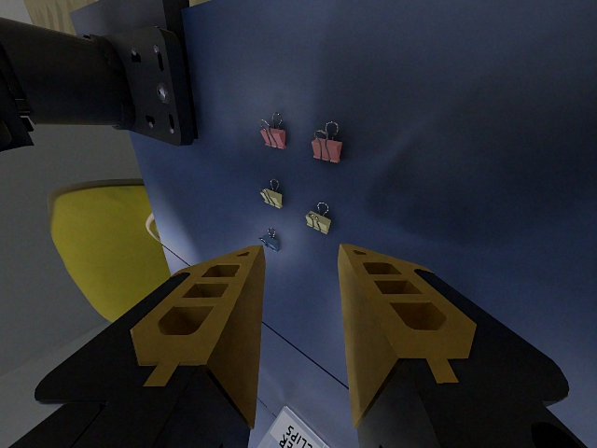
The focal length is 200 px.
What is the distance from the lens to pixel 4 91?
0.129 meters

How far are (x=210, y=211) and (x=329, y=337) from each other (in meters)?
0.160

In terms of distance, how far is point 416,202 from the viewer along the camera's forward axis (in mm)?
92

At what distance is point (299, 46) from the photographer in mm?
97

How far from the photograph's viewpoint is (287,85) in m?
0.108

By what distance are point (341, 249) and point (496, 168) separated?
64 millimetres

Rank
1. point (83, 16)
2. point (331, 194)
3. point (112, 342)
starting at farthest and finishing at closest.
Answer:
point (83, 16) → point (331, 194) → point (112, 342)

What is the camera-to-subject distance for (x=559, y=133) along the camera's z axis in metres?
0.063

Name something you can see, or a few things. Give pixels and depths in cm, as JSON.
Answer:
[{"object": "pink binder clip", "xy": [324, 152], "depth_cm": 10.4}, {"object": "yellow binder clip", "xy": [271, 196], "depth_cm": 13.4}]

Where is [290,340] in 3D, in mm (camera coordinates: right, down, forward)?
(-8, 116, 201)

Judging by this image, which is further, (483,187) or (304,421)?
(304,421)

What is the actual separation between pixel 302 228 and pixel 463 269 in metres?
0.088

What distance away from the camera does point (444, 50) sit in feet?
0.231

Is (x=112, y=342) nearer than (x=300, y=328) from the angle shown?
Yes

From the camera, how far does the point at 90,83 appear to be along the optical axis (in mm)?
149

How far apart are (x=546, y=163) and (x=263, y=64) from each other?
131mm

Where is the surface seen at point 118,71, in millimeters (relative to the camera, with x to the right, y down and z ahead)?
(-142, -120, 158)

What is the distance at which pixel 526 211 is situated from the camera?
0.073 m
